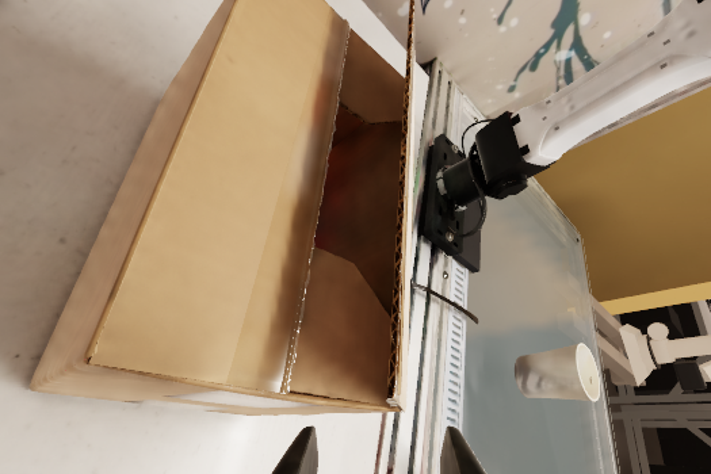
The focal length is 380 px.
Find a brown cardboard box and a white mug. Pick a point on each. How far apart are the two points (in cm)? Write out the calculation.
Brown cardboard box: pixel (237, 290), depth ≈ 14.0 cm
White mug: pixel (551, 373), depth ≈ 54.3 cm
Gap across the image ≈ 33.2 cm
Depth gap = 54.3 - 14.0 = 40.3 cm
Straight-line distance = √(gap across the image² + depth gap²) = √(33.2² + 40.3²) = 52.2 cm
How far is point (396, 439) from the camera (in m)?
0.385
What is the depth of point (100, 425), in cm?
22.5
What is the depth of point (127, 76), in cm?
29.5
